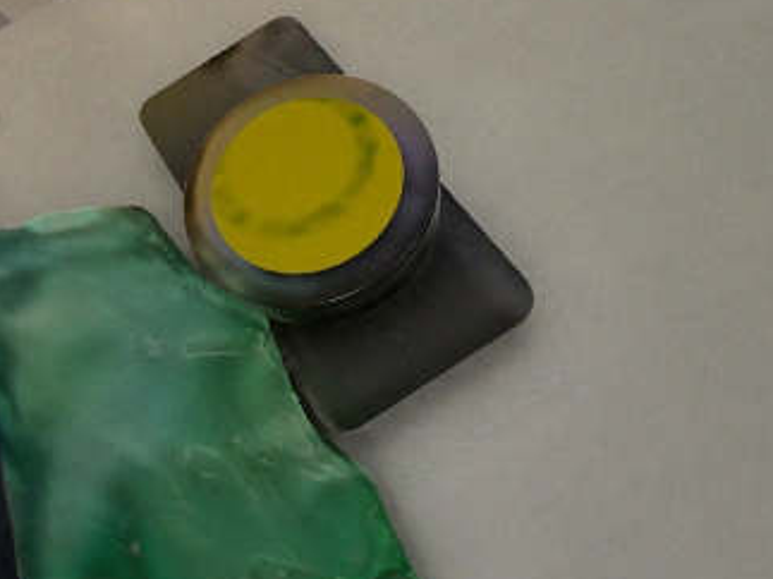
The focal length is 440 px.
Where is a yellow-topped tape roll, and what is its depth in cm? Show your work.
Pixel: (331, 238)
Opposite edges: (226, 289), (409, 106)
Size in the image = sqrt((409 - 226)^2 + (289 - 106)^2) = 259 px
Real size: about 6.4 cm
Distance = focal length * real size / size in the image = 440 * 6.4 / 259 = 10.9 cm
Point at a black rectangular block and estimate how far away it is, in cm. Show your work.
Pixel: (429, 338)
Opposite edges: (301, 392), (495, 243)
Size in the image = sqrt((495 - 301)^2 + (392 - 243)^2) = 245 px
Real size: about 6.4 cm
Distance = focal length * real size / size in the image = 440 * 6.4 / 245 = 11.5 cm
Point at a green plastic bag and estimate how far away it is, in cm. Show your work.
Pixel: (159, 513)
Opposite edges: (10, 513), (349, 455)
Size in the image = sqrt((349 - 10)^2 + (513 - 455)^2) = 344 px
Real size: about 7.8 cm
Distance = focal length * real size / size in the image = 440 * 7.8 / 344 = 10.0 cm
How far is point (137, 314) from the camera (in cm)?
11.2
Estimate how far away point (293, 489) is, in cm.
10.4
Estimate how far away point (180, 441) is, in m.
0.10
